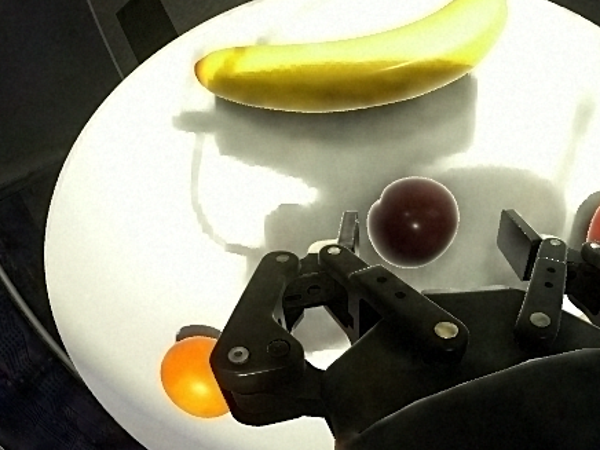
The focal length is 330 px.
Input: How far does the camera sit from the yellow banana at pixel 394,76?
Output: 5.1 in.
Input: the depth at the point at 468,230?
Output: 7.6 in.
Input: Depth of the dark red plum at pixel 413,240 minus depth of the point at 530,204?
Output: -1.2 in.
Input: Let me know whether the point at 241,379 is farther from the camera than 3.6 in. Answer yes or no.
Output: No.
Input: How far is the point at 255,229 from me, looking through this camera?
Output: 8.6 in.
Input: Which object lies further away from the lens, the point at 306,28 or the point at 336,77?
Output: The point at 306,28.
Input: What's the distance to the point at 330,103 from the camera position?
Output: 5.8 in.
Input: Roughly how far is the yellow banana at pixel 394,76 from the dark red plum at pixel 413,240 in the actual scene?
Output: 3.0 in.
